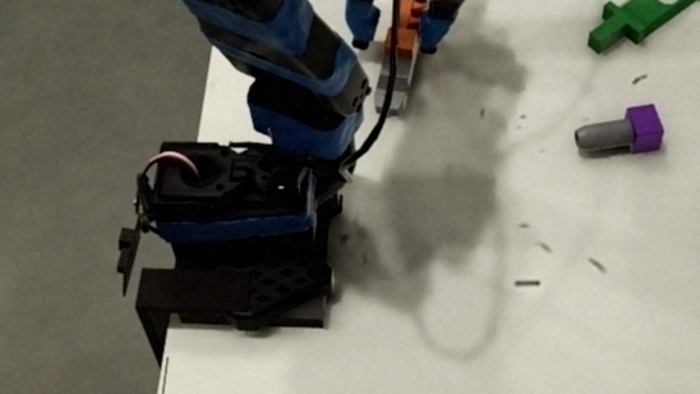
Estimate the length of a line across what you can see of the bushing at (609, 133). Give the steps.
Actual span ≈ 5.0 cm
Opposite edges: (574, 139), (662, 125)
Span in pixels = √((662 - 574)² + (139 - 125)²) = 89 px
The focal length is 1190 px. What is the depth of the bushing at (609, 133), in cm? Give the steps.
Distance from the camera = focal length × actual span / span in pixels = 1190 × 5.0 / 89 = 66.9 cm
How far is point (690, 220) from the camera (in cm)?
66.2
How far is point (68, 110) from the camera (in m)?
1.69
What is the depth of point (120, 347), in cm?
145.1
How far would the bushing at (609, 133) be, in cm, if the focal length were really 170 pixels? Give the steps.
Distance from the camera = focal length × actual span / span in pixels = 170 × 5.0 / 89 = 9.6 cm
